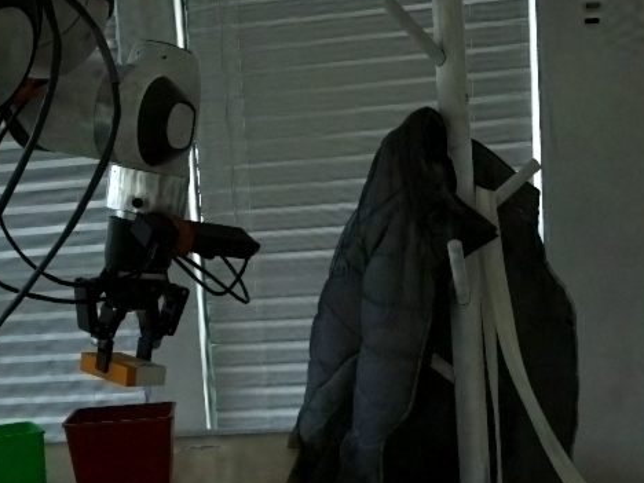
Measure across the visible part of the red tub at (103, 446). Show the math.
Real size ~ 12.0 cm
Opposite edges: (70, 455), (173, 447)
Size in the image = sqrt((173 - 70)**2 + (455 - 447)**2) = 103 px
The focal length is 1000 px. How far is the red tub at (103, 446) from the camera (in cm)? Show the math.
Depth = focal length * real size / size in the image = 1000 * 12.0 / 103 = 116.5 cm
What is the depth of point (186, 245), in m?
1.024
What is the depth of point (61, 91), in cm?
95.9
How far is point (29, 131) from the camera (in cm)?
98.2
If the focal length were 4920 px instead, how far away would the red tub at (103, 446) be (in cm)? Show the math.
Depth = focal length * real size / size in the image = 4920 * 12.0 / 103 = 573.2 cm
